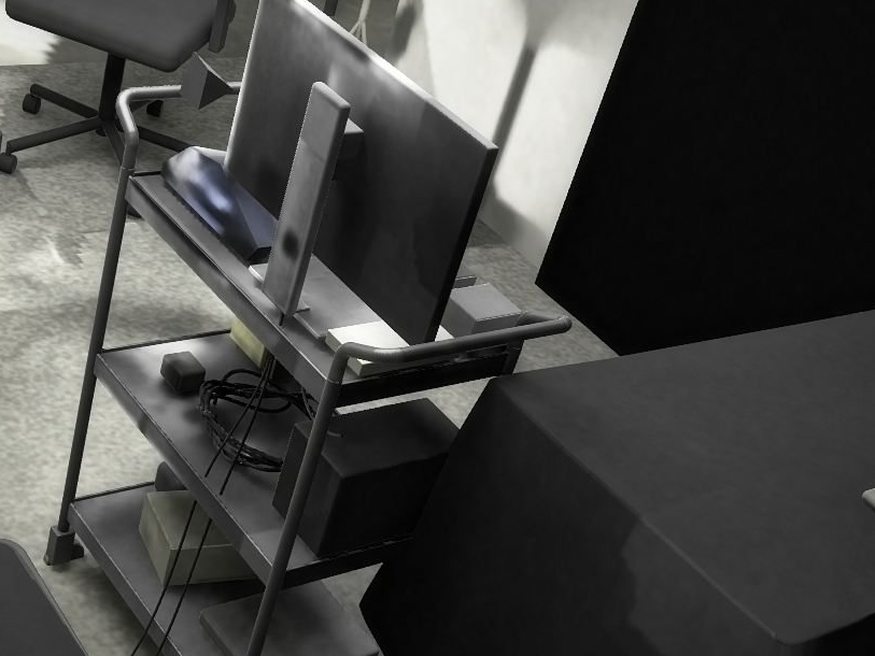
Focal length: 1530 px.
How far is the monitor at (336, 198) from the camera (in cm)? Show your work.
Physical span ~ 38.9 cm
Opposite edges: (296, 319), (383, 59)
Apparent span = sqrt((383 - 296)**2 + (319 - 59)**2) = 274 px
Distance from the camera = focal length * physical span / apparent span = 1530 * 38.9 / 274 = 217.2 cm
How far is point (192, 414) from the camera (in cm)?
255.5
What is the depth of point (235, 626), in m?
2.597
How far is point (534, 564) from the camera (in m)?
2.214
